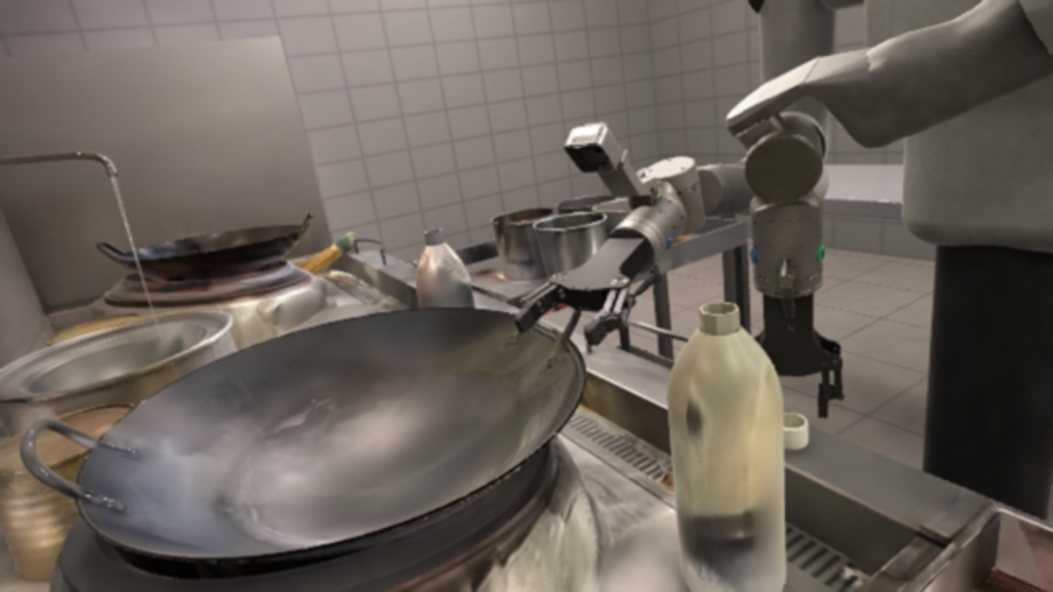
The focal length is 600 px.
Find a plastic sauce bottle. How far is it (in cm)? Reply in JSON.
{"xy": [433, 272], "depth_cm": 90.8}
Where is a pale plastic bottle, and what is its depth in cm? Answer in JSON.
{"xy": [716, 504], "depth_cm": 48.2}
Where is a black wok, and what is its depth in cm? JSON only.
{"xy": [333, 459], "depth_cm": 66.8}
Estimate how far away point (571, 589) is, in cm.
51.7
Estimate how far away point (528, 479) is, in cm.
52.1
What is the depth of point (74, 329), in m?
1.20
